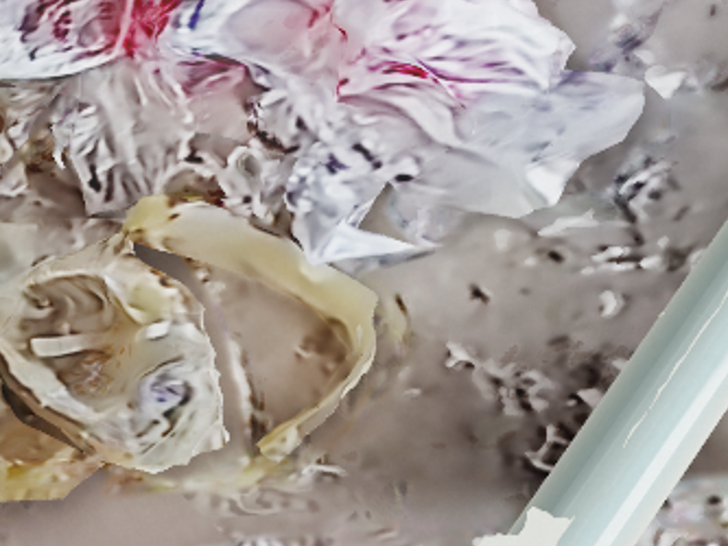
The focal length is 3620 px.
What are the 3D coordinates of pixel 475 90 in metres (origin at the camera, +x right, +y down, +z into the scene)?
(0.089, -0.146, 2.893)

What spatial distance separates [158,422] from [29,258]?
193mm

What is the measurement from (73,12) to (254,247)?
0.256 metres

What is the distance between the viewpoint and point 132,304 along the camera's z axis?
2806 millimetres

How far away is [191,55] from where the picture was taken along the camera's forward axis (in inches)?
113.58

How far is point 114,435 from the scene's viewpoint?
2.750 meters

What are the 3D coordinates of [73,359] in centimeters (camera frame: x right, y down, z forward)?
(-22.5, 6.7, 281.0)

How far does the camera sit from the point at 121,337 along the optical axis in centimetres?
281.3

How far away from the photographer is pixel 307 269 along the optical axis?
2837mm

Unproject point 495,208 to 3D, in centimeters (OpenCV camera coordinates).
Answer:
(10.4, -5.1, 287.5)

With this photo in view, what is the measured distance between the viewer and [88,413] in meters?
2.756

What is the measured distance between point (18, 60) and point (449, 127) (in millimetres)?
349

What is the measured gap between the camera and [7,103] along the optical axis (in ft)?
9.420

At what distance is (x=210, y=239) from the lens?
284.2 centimetres

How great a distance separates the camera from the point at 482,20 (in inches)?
113.91

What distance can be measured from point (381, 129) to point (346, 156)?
0.128 feet
